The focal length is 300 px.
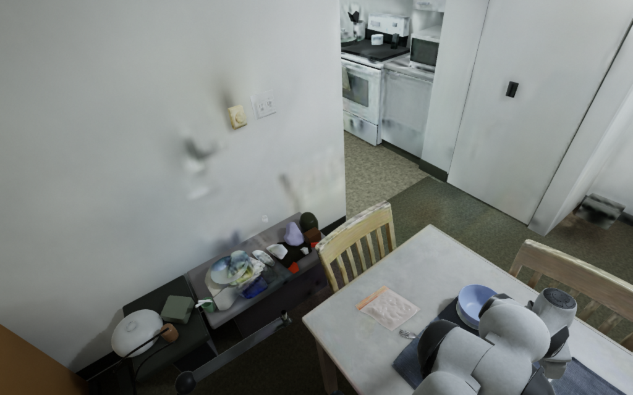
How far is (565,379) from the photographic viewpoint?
918 mm

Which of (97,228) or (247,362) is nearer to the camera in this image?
(97,228)

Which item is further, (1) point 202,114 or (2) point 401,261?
(1) point 202,114

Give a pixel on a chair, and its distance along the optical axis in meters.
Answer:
(609, 287), 1.028 meters

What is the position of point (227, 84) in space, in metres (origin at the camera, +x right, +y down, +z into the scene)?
(-0.405, -0.515, 1.389)

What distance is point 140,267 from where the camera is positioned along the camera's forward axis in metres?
1.594

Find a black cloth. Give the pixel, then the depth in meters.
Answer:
[293, 253], 1.762 meters

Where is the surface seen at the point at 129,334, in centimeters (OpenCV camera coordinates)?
(-86.4, 63.5, 140.4)

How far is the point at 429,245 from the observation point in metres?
1.355

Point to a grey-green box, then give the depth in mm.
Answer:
(182, 310), 1502 mm

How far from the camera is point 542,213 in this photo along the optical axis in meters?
2.197

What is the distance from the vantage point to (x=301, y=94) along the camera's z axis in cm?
164.4

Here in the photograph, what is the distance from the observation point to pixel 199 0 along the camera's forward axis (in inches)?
46.00

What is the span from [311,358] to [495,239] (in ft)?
5.256

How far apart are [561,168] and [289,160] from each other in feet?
5.754

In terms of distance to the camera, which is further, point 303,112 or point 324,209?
point 324,209

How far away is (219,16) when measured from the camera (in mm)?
1235

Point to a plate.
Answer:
[222,275]

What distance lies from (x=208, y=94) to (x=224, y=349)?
1.462 m

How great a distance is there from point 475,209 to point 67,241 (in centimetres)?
270.4

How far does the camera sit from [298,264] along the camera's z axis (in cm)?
171.5
